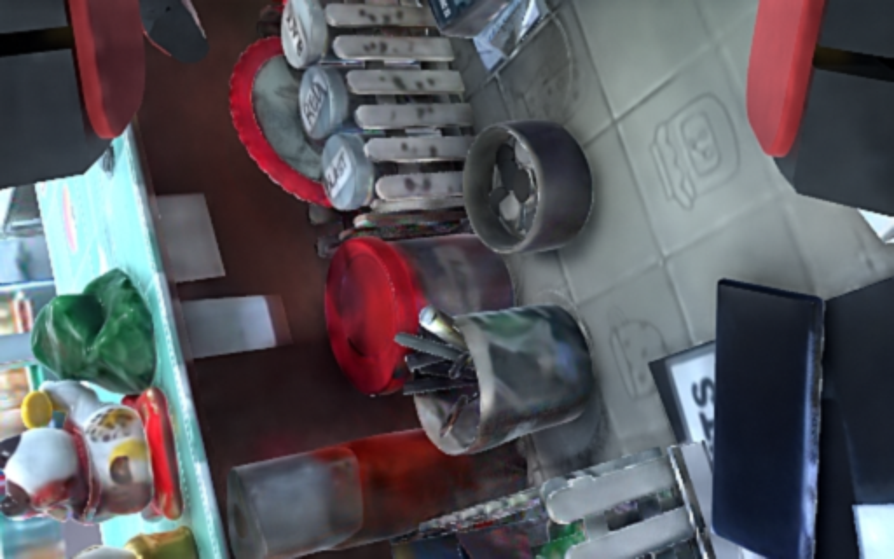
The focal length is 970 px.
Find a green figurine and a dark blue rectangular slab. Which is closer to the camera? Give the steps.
Green figurine: at (93, 325), depth: about 68.1 cm
Dark blue rectangular slab: at (751, 502), depth: about 56.2 cm
Comparison: 56.2 < 68.1
Closer: dark blue rectangular slab
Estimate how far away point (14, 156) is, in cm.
12.9
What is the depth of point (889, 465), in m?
0.495
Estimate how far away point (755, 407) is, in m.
0.552
